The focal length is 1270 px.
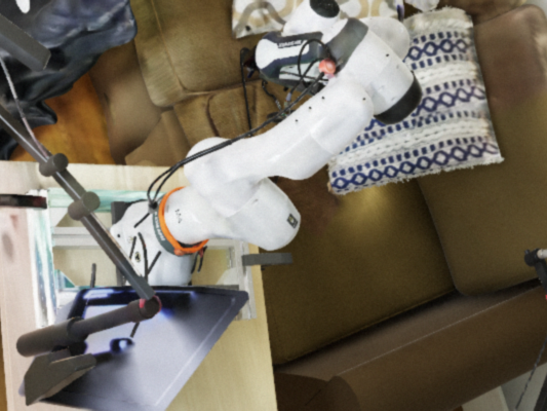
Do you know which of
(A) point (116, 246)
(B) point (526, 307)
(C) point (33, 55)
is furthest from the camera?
(B) point (526, 307)

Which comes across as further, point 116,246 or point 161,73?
point 161,73

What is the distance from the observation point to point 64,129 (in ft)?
11.340

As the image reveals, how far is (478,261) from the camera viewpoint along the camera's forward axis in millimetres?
3427

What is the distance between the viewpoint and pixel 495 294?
3.566m

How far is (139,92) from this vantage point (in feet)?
10.936

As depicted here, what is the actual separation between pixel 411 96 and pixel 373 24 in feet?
0.551

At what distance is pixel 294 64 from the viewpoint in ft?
8.387

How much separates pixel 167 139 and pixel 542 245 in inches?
40.39

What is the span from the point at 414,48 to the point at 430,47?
0.043 meters

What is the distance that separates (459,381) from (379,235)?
1.496 feet

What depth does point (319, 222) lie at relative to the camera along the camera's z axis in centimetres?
328.2

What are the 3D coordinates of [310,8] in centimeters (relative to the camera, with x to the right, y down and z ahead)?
(7.7, -41.1, 265.1)

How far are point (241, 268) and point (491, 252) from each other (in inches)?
36.69

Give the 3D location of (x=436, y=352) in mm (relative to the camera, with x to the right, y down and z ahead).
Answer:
(407, 368, 3167)

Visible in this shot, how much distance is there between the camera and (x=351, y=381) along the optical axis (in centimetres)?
299.8

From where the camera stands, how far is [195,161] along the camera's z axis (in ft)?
7.501

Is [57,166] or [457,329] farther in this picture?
[457,329]

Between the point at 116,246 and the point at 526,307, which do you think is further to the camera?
the point at 526,307

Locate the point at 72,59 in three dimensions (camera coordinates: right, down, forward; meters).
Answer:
(-0.457, -0.332, 2.878)

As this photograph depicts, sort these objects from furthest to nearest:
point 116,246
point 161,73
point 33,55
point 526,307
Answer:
point 526,307 > point 161,73 > point 116,246 > point 33,55

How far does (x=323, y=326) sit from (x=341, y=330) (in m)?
0.060

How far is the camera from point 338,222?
332.2cm
